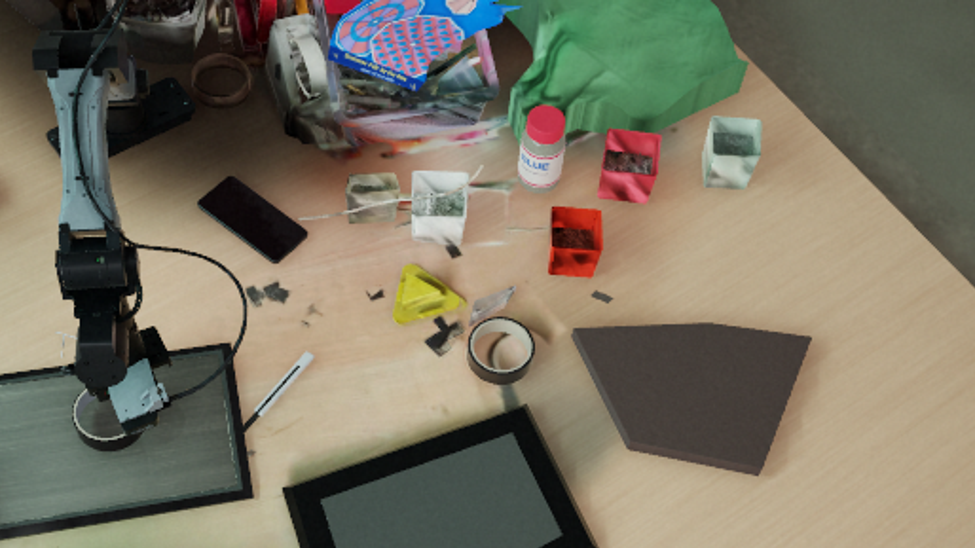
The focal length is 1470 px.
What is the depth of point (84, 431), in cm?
179.9
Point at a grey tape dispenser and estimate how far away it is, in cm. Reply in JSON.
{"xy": [317, 118], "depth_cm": 209.1}
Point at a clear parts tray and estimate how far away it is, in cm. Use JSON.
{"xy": [353, 124], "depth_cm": 205.4}
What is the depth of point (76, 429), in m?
1.807
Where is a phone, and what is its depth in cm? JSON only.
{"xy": [232, 207], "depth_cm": 204.6}
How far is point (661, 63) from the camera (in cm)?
221.7
